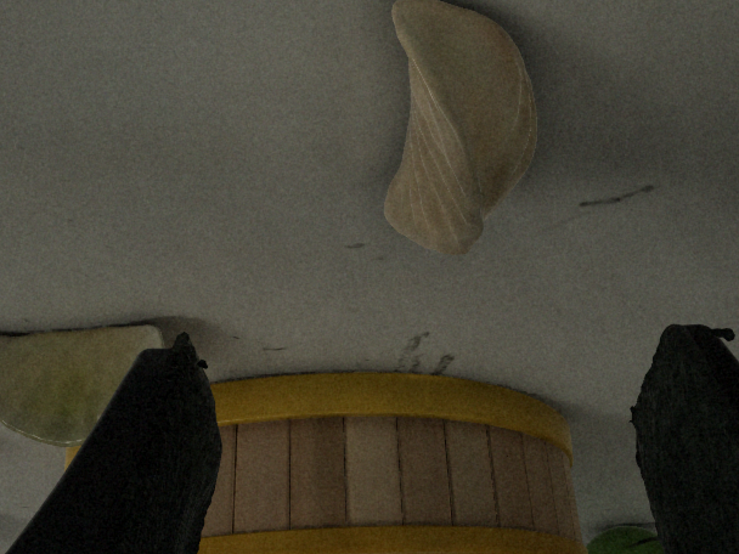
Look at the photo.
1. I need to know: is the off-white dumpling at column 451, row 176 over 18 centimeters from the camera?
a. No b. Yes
a
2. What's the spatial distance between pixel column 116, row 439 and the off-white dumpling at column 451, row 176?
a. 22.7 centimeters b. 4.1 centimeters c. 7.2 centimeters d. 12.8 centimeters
c
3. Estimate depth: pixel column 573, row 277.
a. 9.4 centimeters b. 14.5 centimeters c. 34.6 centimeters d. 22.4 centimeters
d
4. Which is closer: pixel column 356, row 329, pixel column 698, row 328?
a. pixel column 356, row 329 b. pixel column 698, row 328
b
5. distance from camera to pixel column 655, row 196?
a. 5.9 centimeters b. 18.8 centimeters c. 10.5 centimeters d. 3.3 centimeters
b
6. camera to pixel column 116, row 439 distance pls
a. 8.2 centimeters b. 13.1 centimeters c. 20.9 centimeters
a
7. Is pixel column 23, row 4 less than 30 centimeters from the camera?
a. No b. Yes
b
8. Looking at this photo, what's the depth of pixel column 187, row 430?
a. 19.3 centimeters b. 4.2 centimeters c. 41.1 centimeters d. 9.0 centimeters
d
